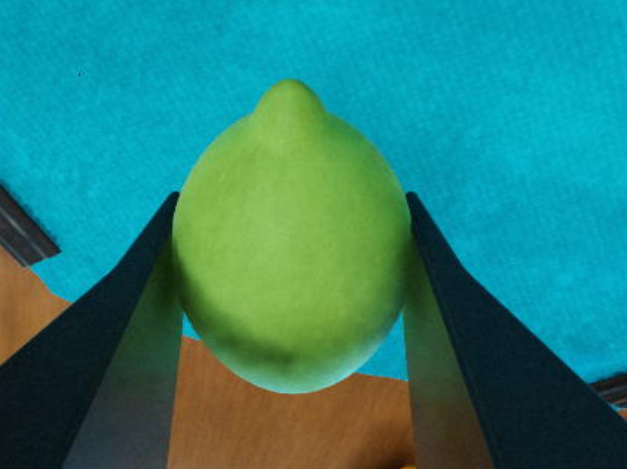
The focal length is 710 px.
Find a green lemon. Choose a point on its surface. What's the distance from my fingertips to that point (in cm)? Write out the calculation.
Where the fingertips would meet: at (297, 217), depth: about 14.7 cm
Green lemon: at (275, 204), depth: about 11.5 cm
Forward = object depth - fingertip depth = 11.5 - 14.7 = -3.2 cm
Right of the fingertips: about -0.3 cm
Down from the fingertips: about -0.5 cm
Straight-line distance = sqrt(forward^2 + right^2 + down^2) = sqrt((-3.2)^2 + (-0.3)^2 + (-0.5)^2) = 3.3 cm
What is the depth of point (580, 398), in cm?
9.2
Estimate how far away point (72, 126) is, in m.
0.205
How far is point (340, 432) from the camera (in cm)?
28.2
